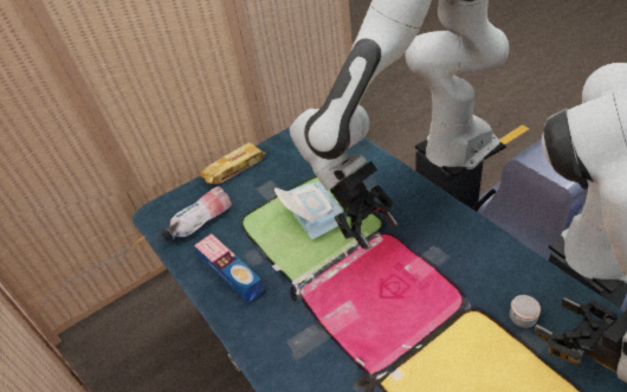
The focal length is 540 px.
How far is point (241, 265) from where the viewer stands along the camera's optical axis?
131.4 centimetres

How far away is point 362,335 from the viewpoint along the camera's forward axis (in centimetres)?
118.5

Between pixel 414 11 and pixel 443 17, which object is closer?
pixel 414 11

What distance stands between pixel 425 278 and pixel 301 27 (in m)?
1.099

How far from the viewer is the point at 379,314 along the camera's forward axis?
1.219 metres

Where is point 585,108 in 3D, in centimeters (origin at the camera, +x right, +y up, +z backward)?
(38.6, 12.4, -75.5)

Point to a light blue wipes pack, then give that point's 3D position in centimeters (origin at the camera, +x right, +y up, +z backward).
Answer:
(320, 211), at (1.8, -4.1, -143.0)

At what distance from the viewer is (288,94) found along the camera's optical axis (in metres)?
2.062

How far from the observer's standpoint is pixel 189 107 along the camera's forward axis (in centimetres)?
186.2

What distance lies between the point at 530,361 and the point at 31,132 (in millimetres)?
1499

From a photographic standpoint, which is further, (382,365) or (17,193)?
(17,193)

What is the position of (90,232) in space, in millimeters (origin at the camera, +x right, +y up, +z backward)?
(-801, -131, -1958)

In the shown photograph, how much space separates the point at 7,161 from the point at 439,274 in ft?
4.304

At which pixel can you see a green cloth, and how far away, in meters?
[272, 217], 1.482 meters

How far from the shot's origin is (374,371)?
1.122 metres

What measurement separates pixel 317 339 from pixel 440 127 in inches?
26.40

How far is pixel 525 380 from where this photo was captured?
3.502 ft

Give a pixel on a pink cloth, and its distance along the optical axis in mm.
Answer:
(390,307), 1228 mm

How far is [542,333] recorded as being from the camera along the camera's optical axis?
105.8cm

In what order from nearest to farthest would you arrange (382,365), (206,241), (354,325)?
(382,365) → (354,325) → (206,241)
